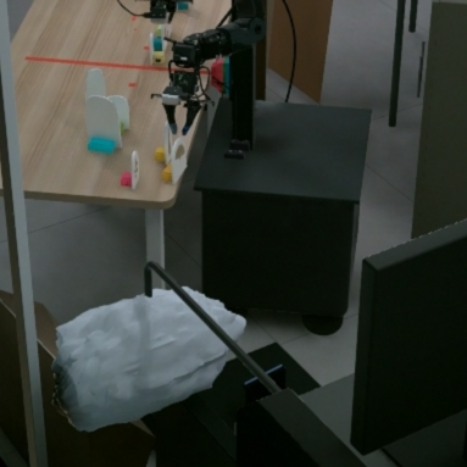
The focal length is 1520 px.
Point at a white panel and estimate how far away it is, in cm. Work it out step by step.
Location: (168, 172)
Edge pixels: (169, 181), (185, 142)
Size in the image = sqrt((185 - 169)**2 + (181 - 142)**2) = 42 px
Real size ~ 10.8 cm
Distance from the camera = focal length * real size / size in the image = 1520 * 10.8 / 42 = 390.9 cm
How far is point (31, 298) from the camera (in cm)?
342.8
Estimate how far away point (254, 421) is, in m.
2.474
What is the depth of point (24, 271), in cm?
337.8
